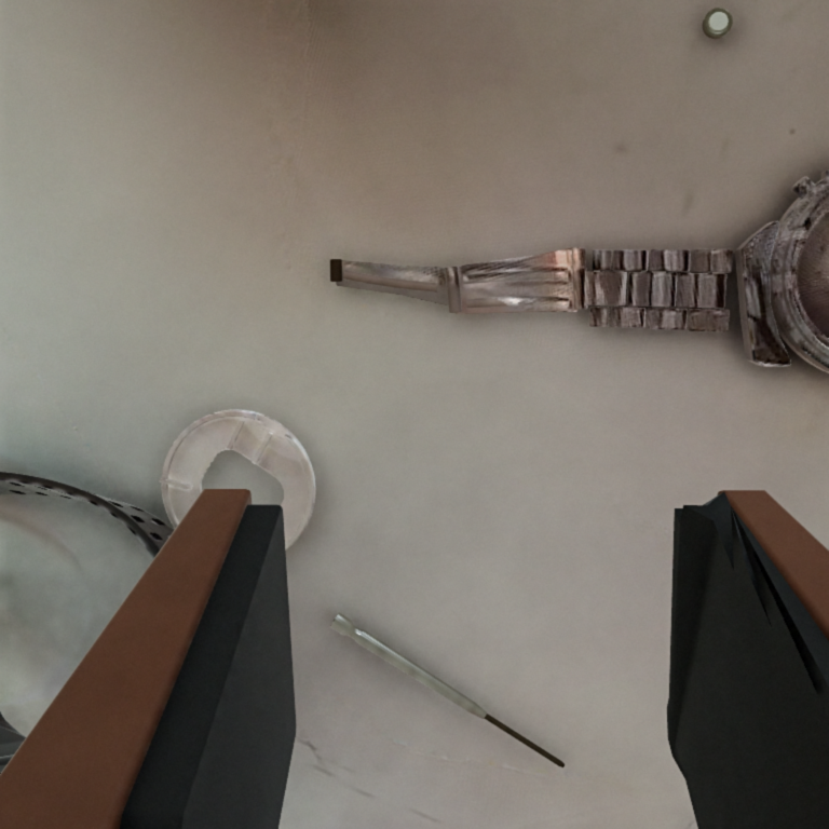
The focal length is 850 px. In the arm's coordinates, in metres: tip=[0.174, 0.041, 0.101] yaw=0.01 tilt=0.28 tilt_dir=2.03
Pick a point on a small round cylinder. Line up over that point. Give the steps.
Small round cylinder: at (715, 23)
Going straight down, the gripper lands at: (506, 431)
Gap right in the picture: about 0.046 m
Gap up in the picture: about 0.095 m
Picture right, in the arm's axes = (cos(yaw), sin(yaw)) = (cos(0.01), sin(0.01)) = (1.000, 0.010)
Picture up, in the arm's axes = (-sin(yaw), cos(yaw)) = (-0.010, 1.000)
Move = gap right * picture right + gap up * picture up = 0.046 * (1.000, 0.010) + 0.095 * (-0.010, 1.000) = (0.045, 0.095) m
Target = tip + move = (0.174, 0.041) + (0.045, 0.095) = (0.219, 0.136) m
Length of the move = sqrt(0.045^2 + 0.095^2) = 0.105 m
Lined up before moving (within 0.02 m)? 0.105 >= 0.02, so no
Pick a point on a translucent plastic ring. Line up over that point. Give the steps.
Translucent plastic ring: at (266, 451)
Going straight down, the gripper lands at: (506, 431)
Gap right in the picture: about -0.061 m
Gap up in the picture: about -0.006 m
Picture right, in the arm's axes = (cos(yaw), sin(yaw)) = (cos(0.01), sin(0.01)) = (1.000, 0.010)
Picture up, in the arm's axes = (-sin(yaw), cos(yaw)) = (-0.010, 1.000)
Move = gap right * picture right + gap up * picture up = -0.061 * (1.000, 0.010) + (-0.006) * (-0.010, 1.000) = (-0.061, -0.007) m
Target = tip + move = (0.174, 0.041) + (-0.061, -0.007) = (0.113, 0.034) m
Length of the move = sqrt((-0.061)^2 + (-0.007)^2) = 0.061 m
Lined up before moving (within 0.02 m)? 0.061 >= 0.02, so no
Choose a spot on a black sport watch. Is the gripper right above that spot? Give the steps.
Black sport watch: at (13, 484)
Going straight down, the gripper lands at: (506, 431)
Gap right in the picture: about -0.124 m
Gap up in the picture: about -0.014 m
Picture right, in the arm's axes = (cos(yaw), sin(yaw)) = (cos(0.01), sin(0.01)) = (1.000, 0.010)
Picture up, in the arm's axes = (-sin(yaw), cos(yaw)) = (-0.010, 1.000)
Move = gap right * picture right + gap up * picture up = -0.124 * (1.000, 0.010) + (-0.014) * (-0.010, 1.000) = (-0.124, -0.015) m
Target = tip + move = (0.174, 0.041) + (-0.124, -0.015) = (0.050, 0.026) m
Length of the move = sqrt((-0.124)^2 + (-0.015)^2) = 0.125 m
Lined up (within 0.02 m)? 0.125 >= 0.02, so no
